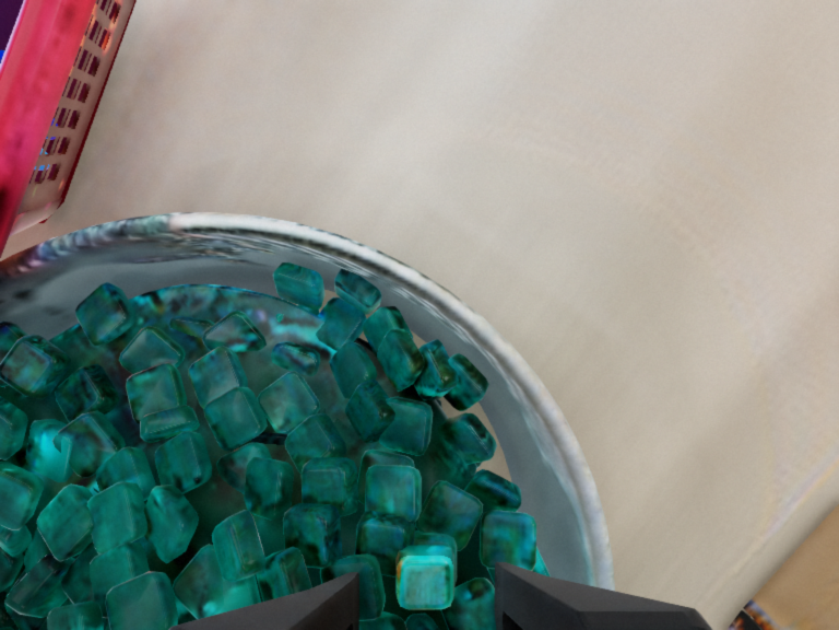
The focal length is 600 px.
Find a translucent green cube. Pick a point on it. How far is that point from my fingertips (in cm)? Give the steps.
Where the fingertips would meet: at (426, 591), depth ≈ 16.0 cm
Translucent green cube: at (414, 581), depth ≈ 16.1 cm
Ahead = object depth − fingertip depth = 16.1 − 16.0 = 0.1 cm
Right of the fingertips ≈ -0.3 cm
Down from the fingertips ≈ -0.2 cm
Straight-line distance = √(ahead² + right² + down²) = √(0.1² + (-0.3)² + (-0.2)²) = 0.4 cm
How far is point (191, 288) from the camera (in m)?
0.202
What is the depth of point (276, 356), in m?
0.200
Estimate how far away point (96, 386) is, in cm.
18.5
